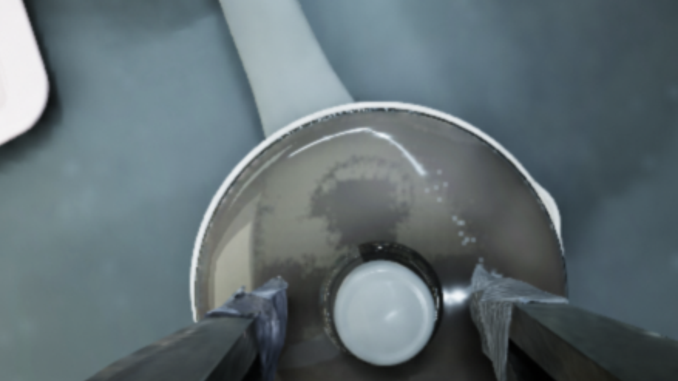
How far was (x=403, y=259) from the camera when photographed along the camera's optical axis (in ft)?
0.495

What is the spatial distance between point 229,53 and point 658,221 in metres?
0.171

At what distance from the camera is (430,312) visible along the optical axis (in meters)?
0.137

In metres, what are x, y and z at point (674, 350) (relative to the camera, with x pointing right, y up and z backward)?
(0.054, -0.026, -0.087)

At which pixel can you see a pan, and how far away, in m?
[311,87], 0.167 m

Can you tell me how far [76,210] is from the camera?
7.83 inches

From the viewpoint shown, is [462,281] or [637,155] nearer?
[462,281]

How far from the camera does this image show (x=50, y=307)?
0.199m

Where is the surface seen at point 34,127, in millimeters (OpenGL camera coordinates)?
(-116, 24, -199)

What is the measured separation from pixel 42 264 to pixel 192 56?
98mm

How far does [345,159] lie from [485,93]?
0.073m

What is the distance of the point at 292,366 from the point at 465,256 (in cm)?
5.9

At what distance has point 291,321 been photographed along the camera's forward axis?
0.505ft

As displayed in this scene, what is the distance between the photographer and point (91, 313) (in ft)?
0.654

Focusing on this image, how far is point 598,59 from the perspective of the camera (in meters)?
0.196

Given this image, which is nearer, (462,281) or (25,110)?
(462,281)

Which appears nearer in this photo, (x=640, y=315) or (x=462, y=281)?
(x=462, y=281)

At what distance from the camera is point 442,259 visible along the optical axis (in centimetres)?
15.3
